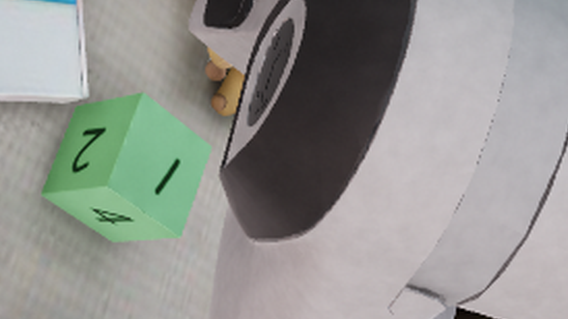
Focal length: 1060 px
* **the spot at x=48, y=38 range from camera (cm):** 63.7
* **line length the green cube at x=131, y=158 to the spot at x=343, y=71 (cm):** 37.6
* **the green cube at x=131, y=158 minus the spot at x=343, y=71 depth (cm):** 36.0
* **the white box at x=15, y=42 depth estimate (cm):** 61.8
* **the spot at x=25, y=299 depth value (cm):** 63.7
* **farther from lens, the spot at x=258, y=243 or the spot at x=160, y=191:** spot at x=160, y=191
